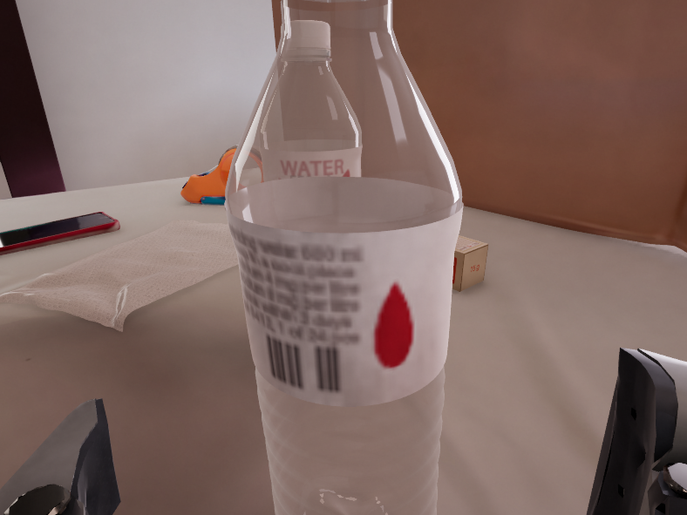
The clear water bottle @ (377, 310) has a depth from the camera of 0.11 m.
Between the off-white textured sheet @ (186, 252) and pixel (501, 212), the one more in the foreground is the off-white textured sheet @ (186, 252).
In this photo, of the phone @ (30, 238) and pixel (685, 47), the one closer to the camera is pixel (685, 47).
A string stretched from the clear water bottle @ (377, 310) to the off-white textured sheet @ (186, 252) would measure 0.46 m.
Looking through the camera, pixel (550, 53) is about 0.56 m away.
